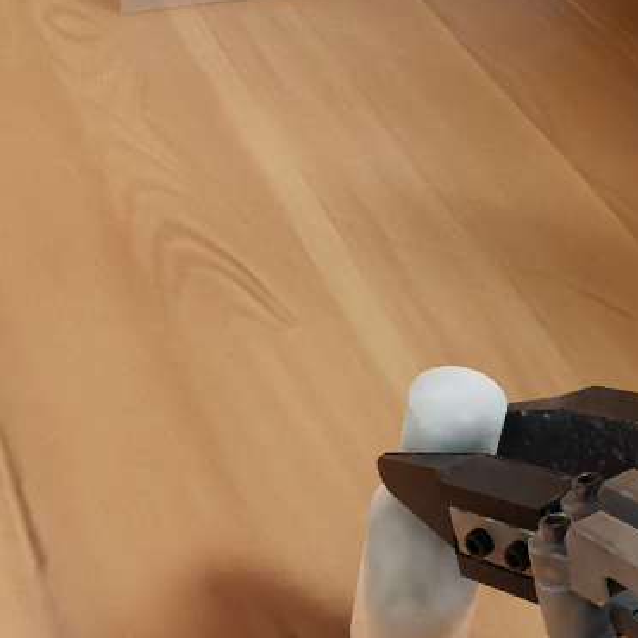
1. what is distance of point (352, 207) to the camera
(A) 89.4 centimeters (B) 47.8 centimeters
(B)
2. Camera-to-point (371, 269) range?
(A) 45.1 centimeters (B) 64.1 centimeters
(A)
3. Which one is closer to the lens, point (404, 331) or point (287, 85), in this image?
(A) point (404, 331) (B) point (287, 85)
(A)
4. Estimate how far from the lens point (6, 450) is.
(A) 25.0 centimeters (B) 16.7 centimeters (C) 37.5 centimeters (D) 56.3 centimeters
(C)
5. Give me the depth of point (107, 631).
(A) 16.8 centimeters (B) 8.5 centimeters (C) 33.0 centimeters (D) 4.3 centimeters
(C)
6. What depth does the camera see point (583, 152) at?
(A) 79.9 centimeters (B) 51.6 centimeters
(B)
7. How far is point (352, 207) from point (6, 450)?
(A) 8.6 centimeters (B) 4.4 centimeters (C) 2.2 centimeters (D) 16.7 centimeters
(D)
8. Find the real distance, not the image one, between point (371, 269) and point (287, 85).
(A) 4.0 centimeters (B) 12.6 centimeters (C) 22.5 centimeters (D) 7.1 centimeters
(B)
